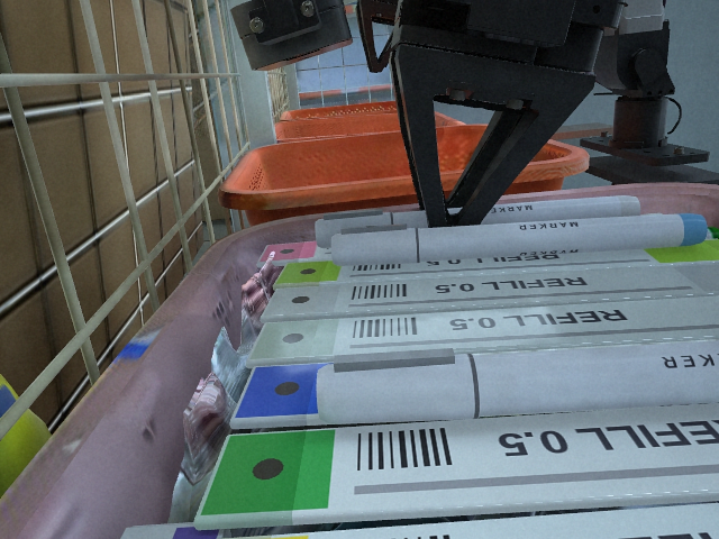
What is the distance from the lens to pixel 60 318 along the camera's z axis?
25.0 centimetres

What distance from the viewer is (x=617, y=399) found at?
0.372 ft

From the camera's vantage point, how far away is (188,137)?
50.1 centimetres

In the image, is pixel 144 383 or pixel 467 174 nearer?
pixel 144 383

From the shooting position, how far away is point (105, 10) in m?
0.297

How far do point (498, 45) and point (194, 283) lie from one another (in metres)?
0.136

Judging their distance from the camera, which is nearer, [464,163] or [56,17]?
[56,17]

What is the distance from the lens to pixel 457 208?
240mm

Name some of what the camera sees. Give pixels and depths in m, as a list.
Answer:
- long flat packet (293, 480): 0.108 m
- white marker (574, 390): 0.113 m

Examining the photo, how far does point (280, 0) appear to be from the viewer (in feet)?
0.601

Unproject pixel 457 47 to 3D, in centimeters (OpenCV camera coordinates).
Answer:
(3.3, -7.4, 18.3)

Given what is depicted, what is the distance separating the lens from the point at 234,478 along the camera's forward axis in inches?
4.32

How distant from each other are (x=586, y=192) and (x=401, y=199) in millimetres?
119

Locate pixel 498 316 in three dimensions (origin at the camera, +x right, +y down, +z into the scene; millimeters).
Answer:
(43, 14, 168)

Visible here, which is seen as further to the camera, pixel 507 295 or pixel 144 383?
pixel 507 295

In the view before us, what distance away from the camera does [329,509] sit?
0.328 feet

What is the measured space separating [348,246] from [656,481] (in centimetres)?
13.6

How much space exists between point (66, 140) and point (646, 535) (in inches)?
10.48
